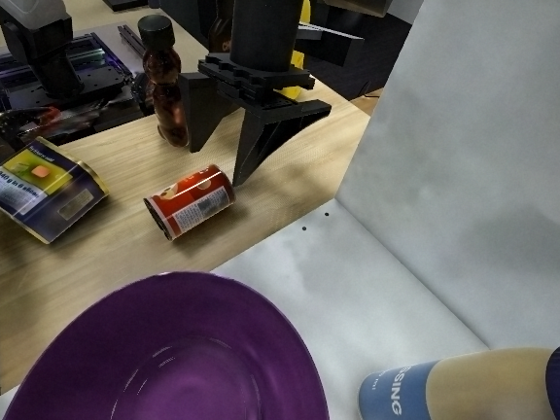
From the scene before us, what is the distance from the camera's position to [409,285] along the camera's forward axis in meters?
0.257

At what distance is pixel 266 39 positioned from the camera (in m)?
0.219

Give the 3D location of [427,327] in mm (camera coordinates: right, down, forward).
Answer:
(121, 97, 238)

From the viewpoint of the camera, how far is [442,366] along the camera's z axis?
4.99 inches

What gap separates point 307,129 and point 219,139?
13.8cm

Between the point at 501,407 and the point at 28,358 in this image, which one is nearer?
the point at 501,407

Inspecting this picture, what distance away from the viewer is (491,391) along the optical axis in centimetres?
9.7

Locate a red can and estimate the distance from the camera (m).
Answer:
(188,200), 0.272 m

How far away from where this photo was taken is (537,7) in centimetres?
13.0

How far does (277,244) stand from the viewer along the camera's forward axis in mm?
264

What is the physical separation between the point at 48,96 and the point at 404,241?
60.5 centimetres

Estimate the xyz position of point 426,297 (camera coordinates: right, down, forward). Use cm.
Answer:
(12.8, 7.7, 25.3)

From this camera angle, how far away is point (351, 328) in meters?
0.229

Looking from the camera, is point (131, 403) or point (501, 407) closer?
point (501, 407)

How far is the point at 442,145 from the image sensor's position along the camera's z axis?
18.9 centimetres

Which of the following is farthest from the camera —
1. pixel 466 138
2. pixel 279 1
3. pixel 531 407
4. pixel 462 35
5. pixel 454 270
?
pixel 454 270

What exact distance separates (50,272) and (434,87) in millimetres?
366

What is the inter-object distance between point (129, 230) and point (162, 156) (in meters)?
0.122
